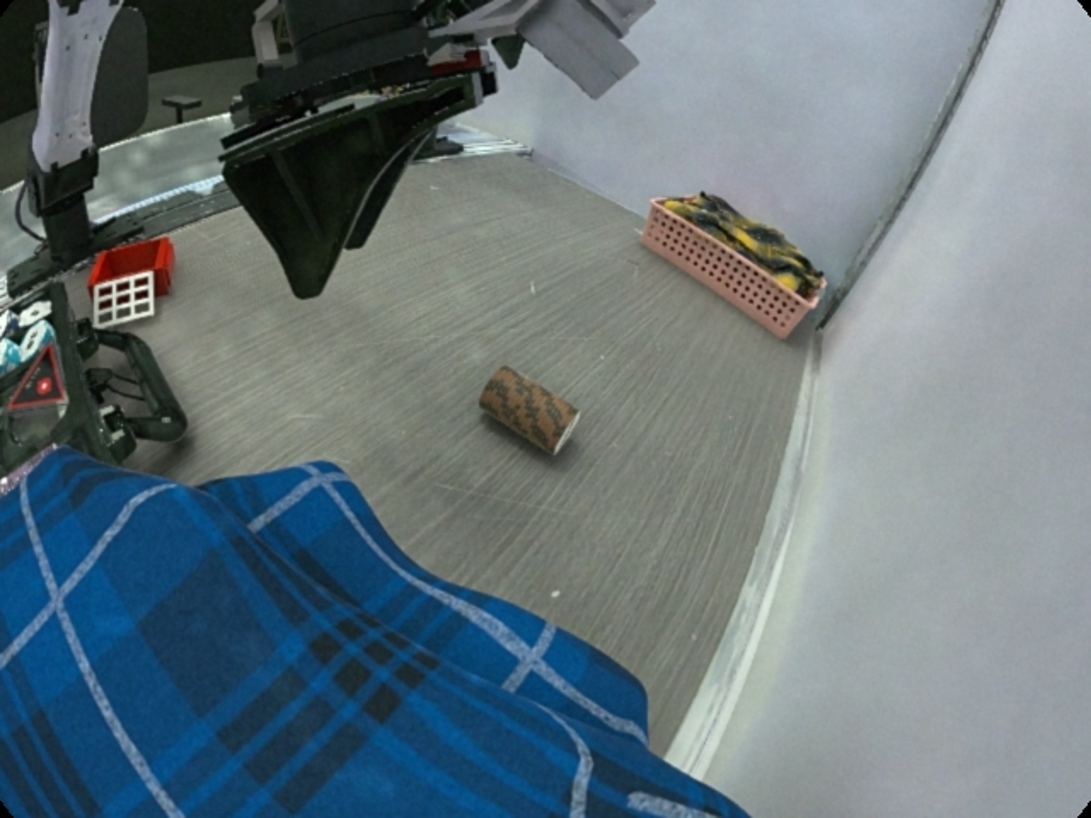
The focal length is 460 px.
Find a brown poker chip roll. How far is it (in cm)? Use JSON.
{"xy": [519, 411], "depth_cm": 32.9}
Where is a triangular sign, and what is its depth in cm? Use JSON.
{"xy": [43, 384], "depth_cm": 18.1}
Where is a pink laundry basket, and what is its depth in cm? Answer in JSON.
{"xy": [698, 273], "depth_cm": 66.0}
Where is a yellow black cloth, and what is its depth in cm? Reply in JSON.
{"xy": [796, 271], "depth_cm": 60.3}
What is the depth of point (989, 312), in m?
0.21
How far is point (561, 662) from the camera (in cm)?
13.0
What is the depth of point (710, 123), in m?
0.73
